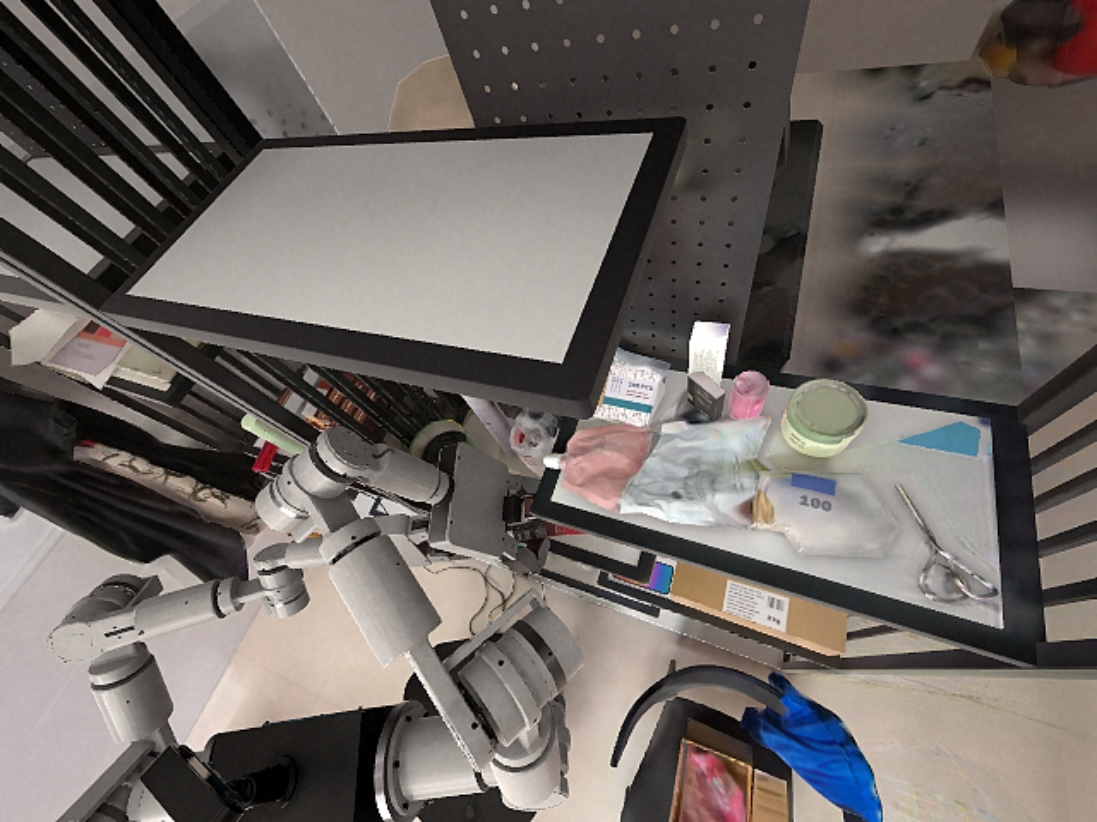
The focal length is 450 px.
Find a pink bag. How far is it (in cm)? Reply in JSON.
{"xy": [609, 459], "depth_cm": 62.7}
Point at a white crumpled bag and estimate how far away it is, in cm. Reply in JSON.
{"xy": [684, 463], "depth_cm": 60.3}
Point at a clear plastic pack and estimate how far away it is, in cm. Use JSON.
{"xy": [832, 506], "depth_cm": 52.1}
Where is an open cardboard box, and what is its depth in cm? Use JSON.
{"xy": [731, 752], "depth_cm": 100.6}
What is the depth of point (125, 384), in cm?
100.8
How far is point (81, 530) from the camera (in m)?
1.21
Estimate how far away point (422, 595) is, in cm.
49.7
